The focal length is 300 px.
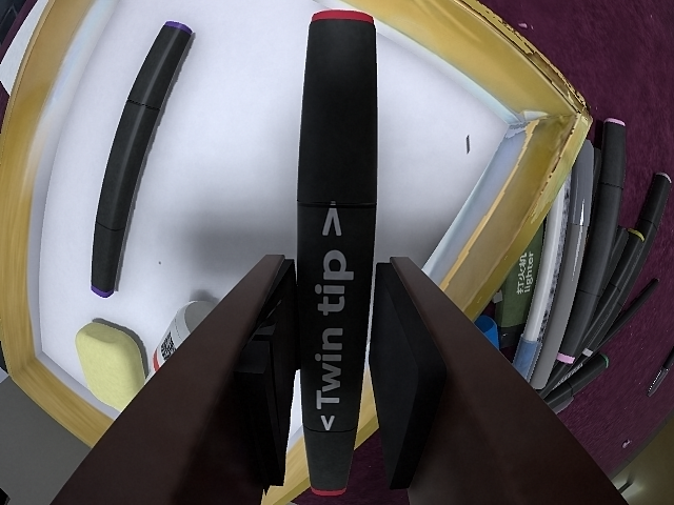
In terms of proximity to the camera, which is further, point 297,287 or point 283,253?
point 283,253

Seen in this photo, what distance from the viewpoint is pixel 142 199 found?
123 mm

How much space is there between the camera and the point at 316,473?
78 millimetres

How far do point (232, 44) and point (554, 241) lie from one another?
6.80 inches

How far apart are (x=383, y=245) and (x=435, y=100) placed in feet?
0.219

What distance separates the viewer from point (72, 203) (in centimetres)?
12.3

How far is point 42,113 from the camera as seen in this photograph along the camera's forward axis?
8.9 centimetres

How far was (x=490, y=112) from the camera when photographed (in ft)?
0.364

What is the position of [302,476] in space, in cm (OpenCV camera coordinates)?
(-1.8, 11.9, 12.9)

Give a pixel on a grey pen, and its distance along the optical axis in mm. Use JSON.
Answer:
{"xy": [556, 320], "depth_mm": 127}

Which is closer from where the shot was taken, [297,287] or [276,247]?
[297,287]

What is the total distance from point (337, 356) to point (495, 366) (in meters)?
0.042

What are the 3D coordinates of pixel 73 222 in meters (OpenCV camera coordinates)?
(-0.151, -0.017, 0.126)

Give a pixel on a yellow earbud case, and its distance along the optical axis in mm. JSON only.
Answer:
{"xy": [119, 383], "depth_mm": 129}

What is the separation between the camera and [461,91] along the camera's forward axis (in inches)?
4.29

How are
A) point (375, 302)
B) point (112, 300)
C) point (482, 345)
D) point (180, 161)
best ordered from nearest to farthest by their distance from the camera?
point (482, 345) → point (375, 302) → point (180, 161) → point (112, 300)

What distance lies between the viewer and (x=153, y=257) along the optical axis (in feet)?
0.431

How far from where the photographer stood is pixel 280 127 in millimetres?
115
